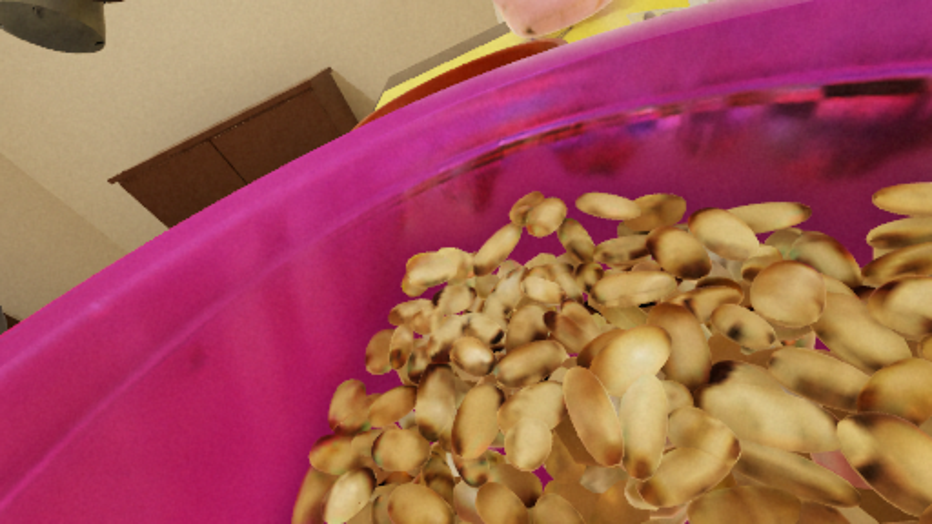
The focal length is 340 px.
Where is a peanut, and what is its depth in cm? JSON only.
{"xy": [332, 510], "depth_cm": 8.5}
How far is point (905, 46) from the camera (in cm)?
6.4
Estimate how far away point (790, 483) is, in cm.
4.7
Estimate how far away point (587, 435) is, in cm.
5.2
